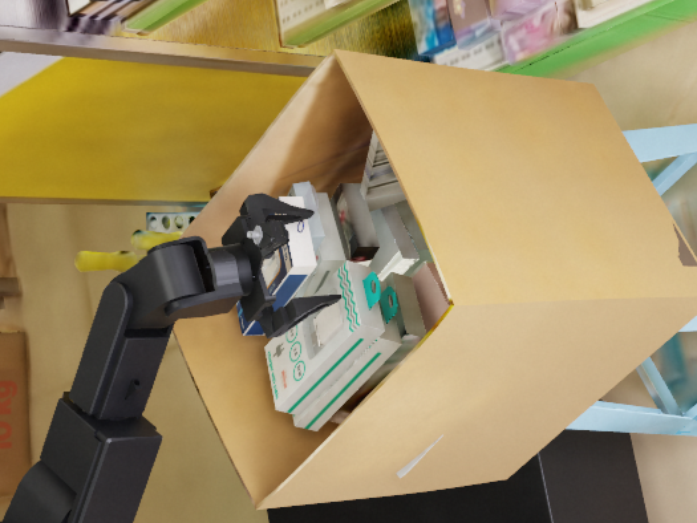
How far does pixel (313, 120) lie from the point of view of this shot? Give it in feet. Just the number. 6.4
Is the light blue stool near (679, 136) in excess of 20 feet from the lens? No.
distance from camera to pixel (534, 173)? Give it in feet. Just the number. 6.4
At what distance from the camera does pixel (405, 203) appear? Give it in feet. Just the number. 7.0
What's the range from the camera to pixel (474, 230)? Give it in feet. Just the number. 6.0
